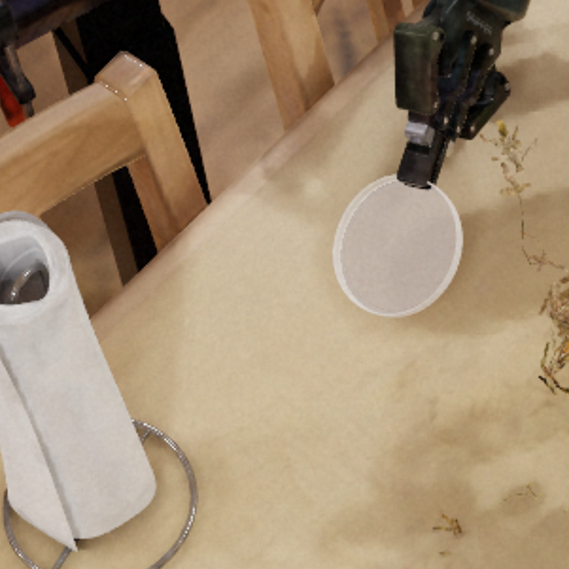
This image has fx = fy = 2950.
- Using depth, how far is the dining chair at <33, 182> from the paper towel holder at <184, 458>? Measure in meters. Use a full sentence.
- The Euclidean distance from the dining chair at <33, 182> to the paper towel holder at <184, 458> measures 0.21 m.
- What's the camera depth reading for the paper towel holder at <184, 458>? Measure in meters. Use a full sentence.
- The depth at the paper towel holder at <184, 458> is 1.92 m.
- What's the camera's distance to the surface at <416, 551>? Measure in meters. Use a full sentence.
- The depth of the surface at <416, 551> is 1.88 m.
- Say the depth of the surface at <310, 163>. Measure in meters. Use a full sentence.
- From the viewpoint of this photo, the surface at <310, 163> is 2.04 m away.
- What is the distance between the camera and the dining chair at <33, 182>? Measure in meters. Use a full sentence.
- The estimated depth of the dining chair at <33, 182> from the camera is 1.95 m.
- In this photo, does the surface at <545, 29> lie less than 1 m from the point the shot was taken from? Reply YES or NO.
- NO
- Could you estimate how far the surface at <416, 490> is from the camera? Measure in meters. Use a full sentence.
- Measured from the camera, the surface at <416, 490> is 1.90 m away.
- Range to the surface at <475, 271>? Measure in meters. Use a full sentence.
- The surface at <475, 271> lies at roughly 1.98 m from the camera.
